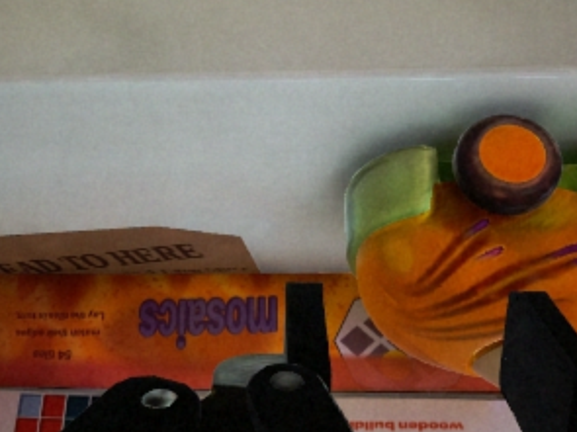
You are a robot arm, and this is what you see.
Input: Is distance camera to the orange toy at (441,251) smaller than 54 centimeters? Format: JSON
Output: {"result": true}
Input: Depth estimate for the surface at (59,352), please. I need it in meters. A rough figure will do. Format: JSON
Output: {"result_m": 0.35}
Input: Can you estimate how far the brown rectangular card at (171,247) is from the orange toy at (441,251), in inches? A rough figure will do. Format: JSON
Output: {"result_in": 5}
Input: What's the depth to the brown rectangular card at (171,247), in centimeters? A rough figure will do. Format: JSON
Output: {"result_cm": 34}
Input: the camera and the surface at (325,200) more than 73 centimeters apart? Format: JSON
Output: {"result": false}
